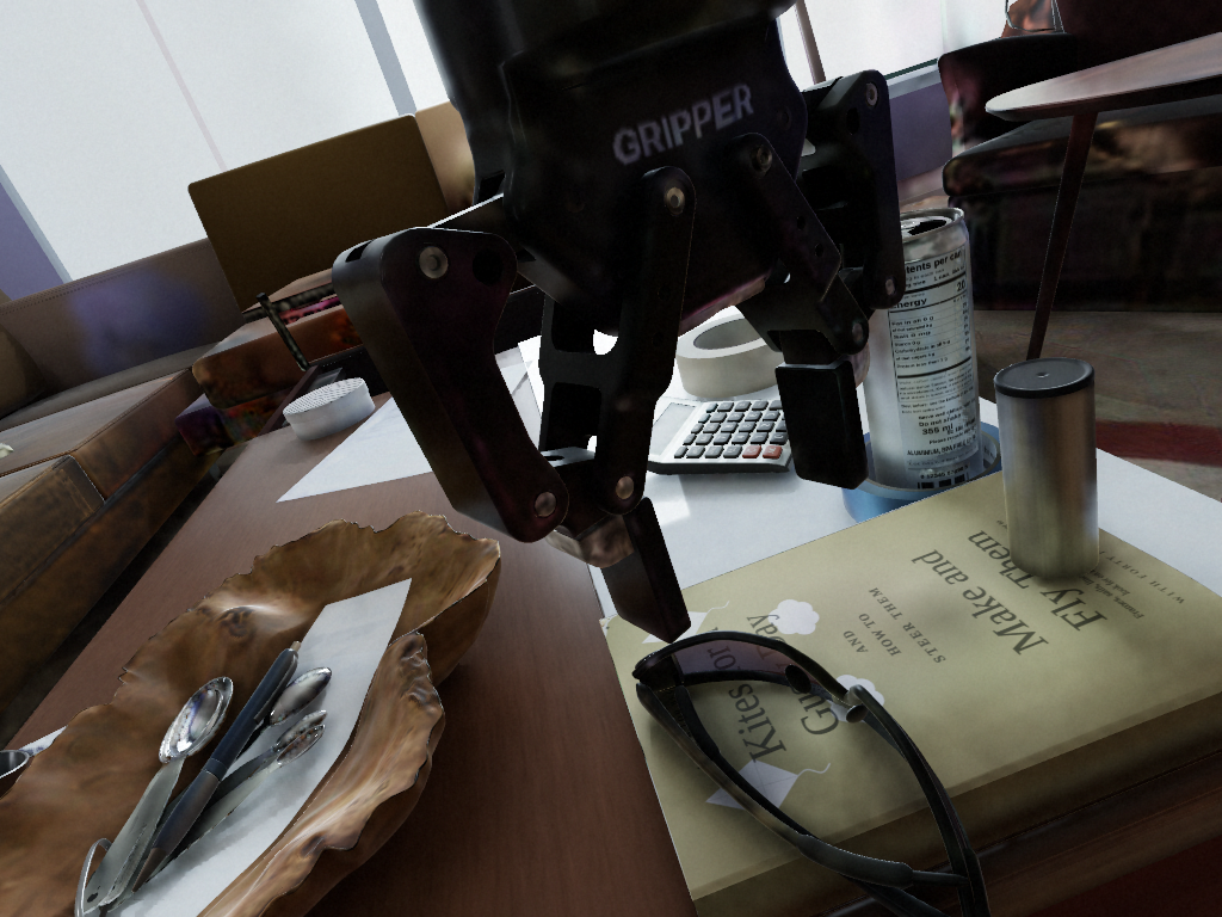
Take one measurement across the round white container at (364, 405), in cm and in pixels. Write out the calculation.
Actual size ≈ 10.3 cm
Edge pixels: (296, 435), (373, 403)
Size in pixels = √((373 - 296)² + (435 - 403)²) = 83 px
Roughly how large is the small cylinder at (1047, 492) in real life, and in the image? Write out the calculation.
Actual size ≈ 8.6 cm
Edge pixels: (1044, 358), (1049, 578)
Size in pixels = √((1049 - 1044)² + (578 - 358)²) = 220 px
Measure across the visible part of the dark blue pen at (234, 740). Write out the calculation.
Actual size ≈ 13.8 cm
Edge pixels: (132, 892), (300, 643)
Size in pixels = √((300 - 132)² + (892 - 643)²) = 300 px
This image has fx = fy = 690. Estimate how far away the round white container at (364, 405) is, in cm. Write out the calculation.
Depth = focal length · actual size / size in pixels = 690 · 10.3 / 83 = 85.6 cm
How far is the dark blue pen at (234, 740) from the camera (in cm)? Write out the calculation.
Depth = focal length · actual size / size in pixels = 690 · 13.8 / 300 = 31.7 cm
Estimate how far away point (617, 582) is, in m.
0.167
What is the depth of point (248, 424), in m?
1.703
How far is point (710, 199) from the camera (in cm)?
14.5
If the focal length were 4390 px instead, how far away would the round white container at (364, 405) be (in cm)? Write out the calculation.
Depth = focal length · actual size / size in pixels = 4390 · 10.3 / 83 = 544.8 cm
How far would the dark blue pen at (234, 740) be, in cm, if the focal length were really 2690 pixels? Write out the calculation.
Depth = focal length · actual size / size in pixels = 2690 · 13.8 / 300 = 123.7 cm
